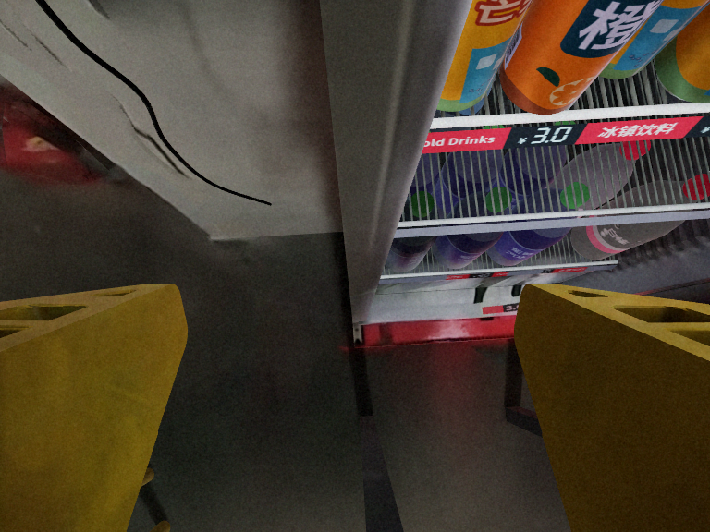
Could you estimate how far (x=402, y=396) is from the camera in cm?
141.8

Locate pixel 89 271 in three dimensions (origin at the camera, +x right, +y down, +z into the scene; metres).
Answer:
(-0.893, 0.017, 1.497)

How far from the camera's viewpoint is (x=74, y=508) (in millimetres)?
61

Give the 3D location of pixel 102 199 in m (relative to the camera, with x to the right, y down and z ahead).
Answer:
(-0.877, -0.229, 1.544)

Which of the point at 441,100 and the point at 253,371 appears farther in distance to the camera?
the point at 253,371

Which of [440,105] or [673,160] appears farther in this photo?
[673,160]

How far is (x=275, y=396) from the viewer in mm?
1419

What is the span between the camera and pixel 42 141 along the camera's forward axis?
134.9 cm

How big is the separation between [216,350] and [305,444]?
41.3 cm

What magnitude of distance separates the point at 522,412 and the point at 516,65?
1.208m

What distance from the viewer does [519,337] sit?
0.307 ft

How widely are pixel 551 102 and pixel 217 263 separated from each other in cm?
136.1

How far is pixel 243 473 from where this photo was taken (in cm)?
137.5

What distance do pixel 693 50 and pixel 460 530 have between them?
4.685 feet

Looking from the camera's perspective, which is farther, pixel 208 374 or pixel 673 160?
pixel 208 374

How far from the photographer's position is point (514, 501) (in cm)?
135.9

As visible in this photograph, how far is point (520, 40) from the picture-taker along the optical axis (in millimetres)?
258
